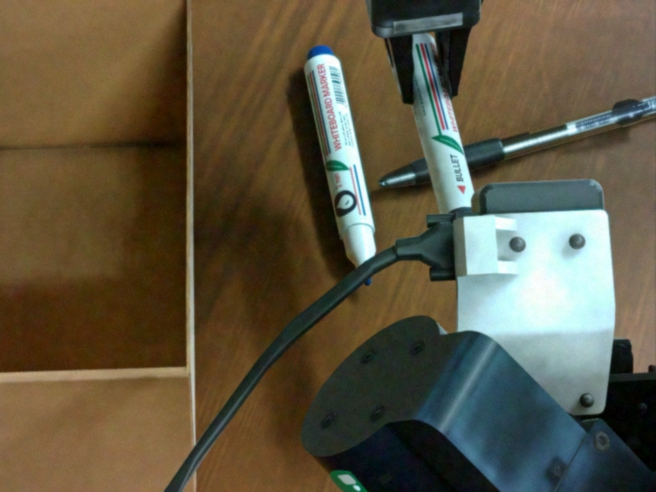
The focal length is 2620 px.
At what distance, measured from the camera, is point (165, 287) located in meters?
1.110

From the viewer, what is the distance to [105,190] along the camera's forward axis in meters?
1.140

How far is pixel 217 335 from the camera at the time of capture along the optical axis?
1.098 metres

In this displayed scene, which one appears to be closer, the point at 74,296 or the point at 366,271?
the point at 366,271

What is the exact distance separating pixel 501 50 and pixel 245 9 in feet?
0.390

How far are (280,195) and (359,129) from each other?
0.165ft

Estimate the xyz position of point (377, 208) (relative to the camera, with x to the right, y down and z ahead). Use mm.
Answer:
(21, -16, 1137)

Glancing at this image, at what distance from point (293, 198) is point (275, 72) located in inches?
2.80

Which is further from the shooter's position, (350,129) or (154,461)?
(350,129)

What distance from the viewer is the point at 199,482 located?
1.057 m

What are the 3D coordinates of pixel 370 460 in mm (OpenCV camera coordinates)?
(13, 63, 773)

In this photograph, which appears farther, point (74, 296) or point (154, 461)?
point (74, 296)

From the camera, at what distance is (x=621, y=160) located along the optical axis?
45.34 inches

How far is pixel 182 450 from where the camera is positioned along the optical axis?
3.310ft

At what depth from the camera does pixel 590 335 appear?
2.878 feet

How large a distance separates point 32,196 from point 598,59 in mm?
262

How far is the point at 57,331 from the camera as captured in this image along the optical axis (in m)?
1.097
